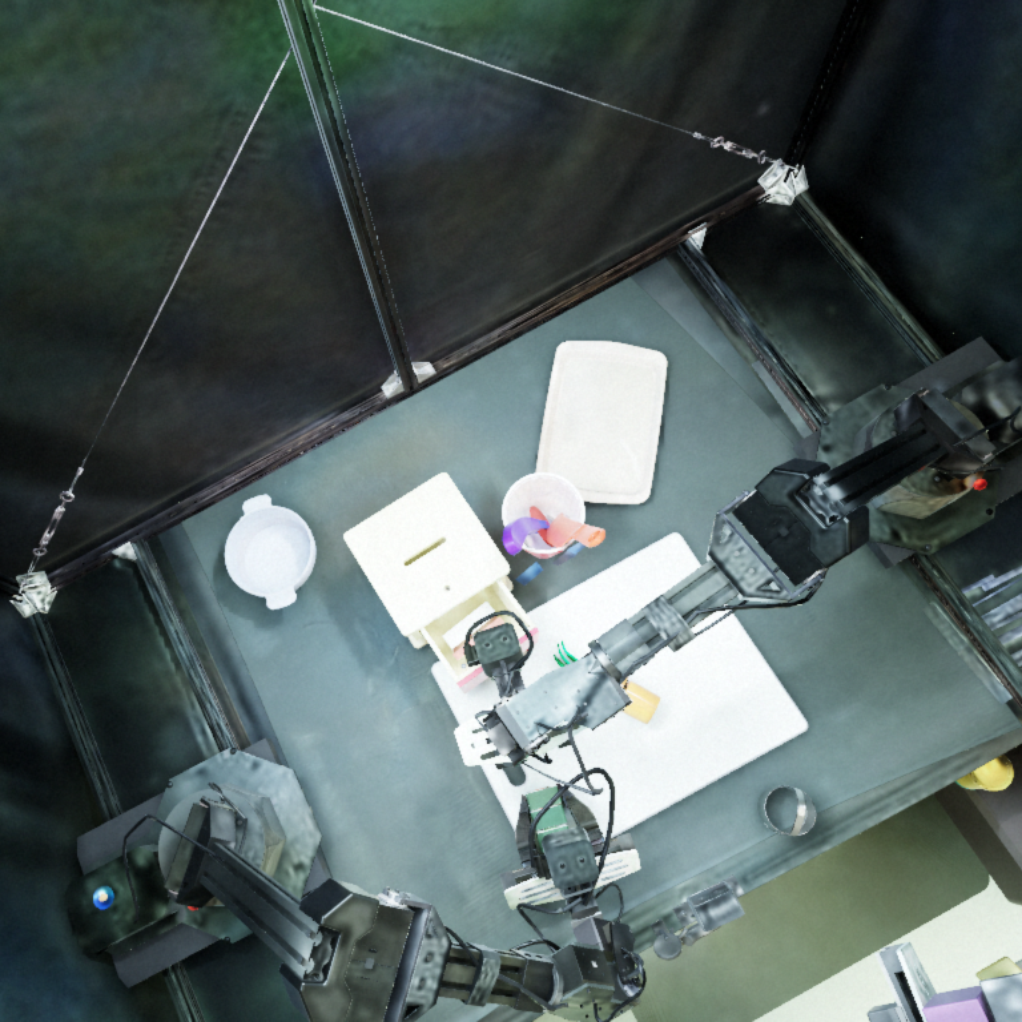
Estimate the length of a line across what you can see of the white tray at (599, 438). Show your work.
Physical size ≈ 15.2 cm
Edge pixels: (544, 413), (660, 430)
Apparent size = √((660 − 544)² + (430 − 413)²) = 117 px
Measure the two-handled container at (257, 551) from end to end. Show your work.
Physical size ≈ 11.9 cm
Edge pixels: (245, 590), (294, 512)
Apparent size = √((294 − 245)² + (590 − 512)²) = 92 px
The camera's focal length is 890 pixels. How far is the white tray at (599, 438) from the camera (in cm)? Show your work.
Distance = focal length × physical size / apparent size = 890 × 15.2 / 117 = 115.6 cm
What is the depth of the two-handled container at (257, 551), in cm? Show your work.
Distance = focal length × physical size / apparent size = 890 × 11.9 / 92 = 115.1 cm
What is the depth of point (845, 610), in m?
1.086
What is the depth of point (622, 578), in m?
1.128
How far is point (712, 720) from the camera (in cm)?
106.4
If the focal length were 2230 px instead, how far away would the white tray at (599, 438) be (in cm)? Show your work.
Distance = focal length × physical size / apparent size = 2230 × 15.2 / 117 = 289.7 cm
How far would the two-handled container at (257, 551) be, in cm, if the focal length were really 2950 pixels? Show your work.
Distance = focal length × physical size / apparent size = 2950 × 11.9 / 92 = 381.6 cm
